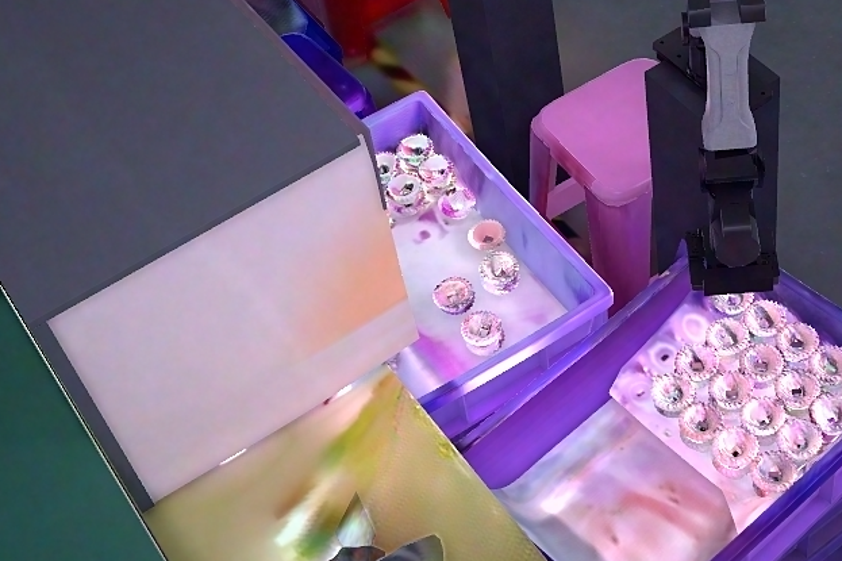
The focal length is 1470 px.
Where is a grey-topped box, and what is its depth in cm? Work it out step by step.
Pixel: (183, 289)
Edges: (4, 285), (328, 87)
Size in pixels = sqrt((328 - 4)**2 + (285 - 87)**2) = 380 px
Physical size ~ 42.1 cm
Distance = focal length * physical size / size in pixels = 1470 * 42.1 / 380 = 162.9 cm
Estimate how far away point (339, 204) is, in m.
1.650
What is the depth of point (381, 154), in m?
2.446
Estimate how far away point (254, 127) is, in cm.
162.6
